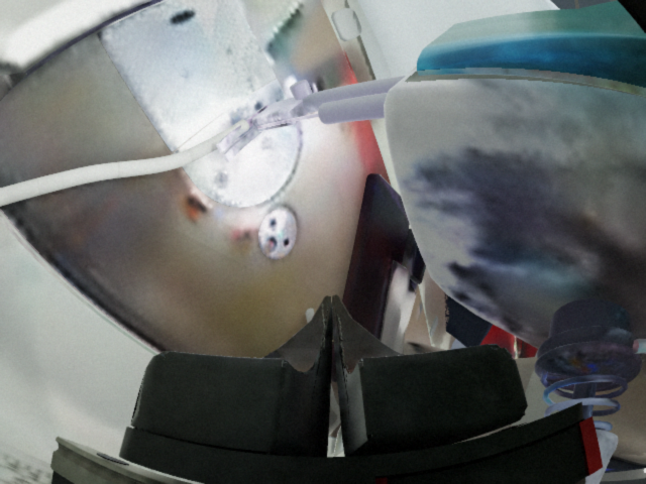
**Question:** Which is nearer to the camera, would you say: the white cord at pixel (x=131, y=170) or pixel (x=291, y=273)?
**Answer:** The white cord at pixel (x=131, y=170).

**Question:** What's the z-distance of pixel (x=405, y=11) from the camera (centimeters)?
**Answer:** 13.4 centimetres.

**Question:** Pixel (x=439, y=21) is further than pixel (x=204, y=452) by how much (centimeters)?
**Answer:** 10.9 centimetres.

**Question:** Compute the depth of pixel (x=286, y=311) in camera coordinates. (Unit: centimeters)
**Answer:** 14.4 centimetres.

**Question:** what depth is pixel (x=371, y=170) at
(Unit: centimeters)
**Answer:** 19.1 centimetres.

**Question:** Find the distance between the white cord at pixel (x=131, y=170) and pixel (x=204, y=452). (Unit: centimeters)
**Answer:** 8.3 centimetres.

**Question:** Using depth, how far is pixel (x=439, y=21) from pixel (x=291, y=273) (centimeters)?
**Answer:** 17.6 centimetres.

